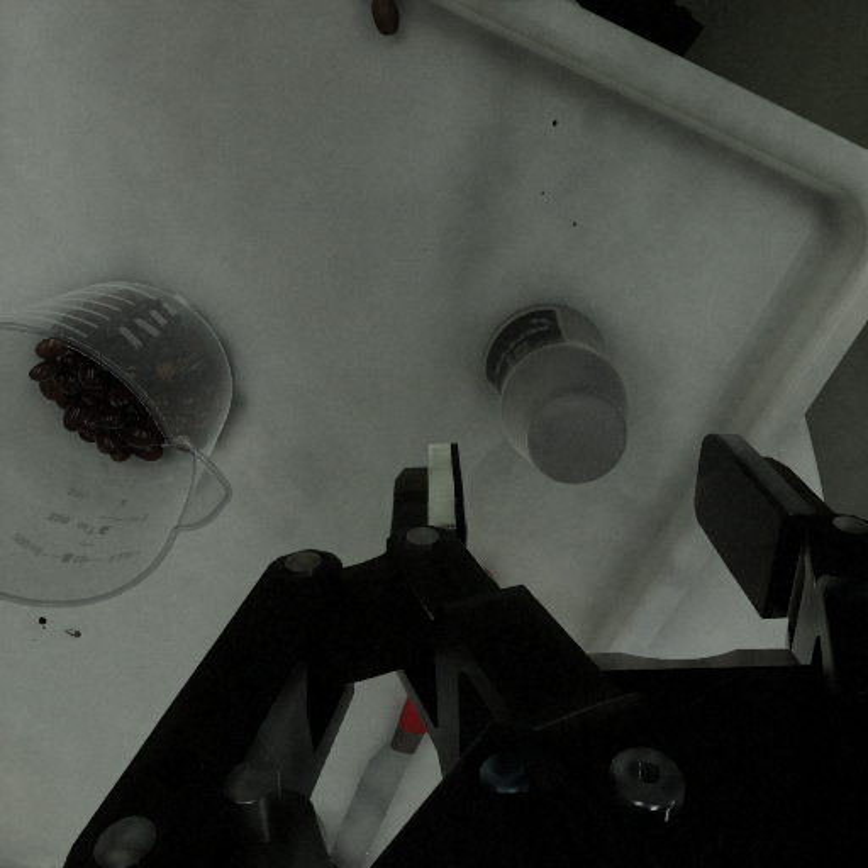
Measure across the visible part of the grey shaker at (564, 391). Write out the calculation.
True size ≈ 3.6 cm
Opposite edges: (501, 419), (615, 369)
Size in pixels = sqrt((615 - 501)^2 + (419 - 369)^2) = 124 px
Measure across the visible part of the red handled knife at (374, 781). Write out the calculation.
True size ≈ 1.7 cm
Opposite edges: (362, 776), (396, 792)
Size in pixels = sqrt((396 - 362)^2 + (792 - 776)^2) = 38 px
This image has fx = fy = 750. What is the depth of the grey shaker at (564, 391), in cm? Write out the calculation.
Distance = focal length * true size / size in pixels = 750 * 3.6 / 124 = 21.8 cm
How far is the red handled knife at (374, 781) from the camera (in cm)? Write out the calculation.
Distance = focal length * true size / size in pixels = 750 * 1.7 / 38 = 33.6 cm
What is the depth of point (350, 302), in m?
0.262
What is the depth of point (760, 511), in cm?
13.6
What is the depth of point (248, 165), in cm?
24.4
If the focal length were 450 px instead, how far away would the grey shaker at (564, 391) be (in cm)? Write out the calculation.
Distance = focal length * true size / size in pixels = 450 * 3.6 / 124 = 13.1 cm
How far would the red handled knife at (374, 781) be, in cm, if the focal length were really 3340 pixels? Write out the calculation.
Distance = focal length * true size / size in pixels = 3340 * 1.7 / 38 = 149.4 cm
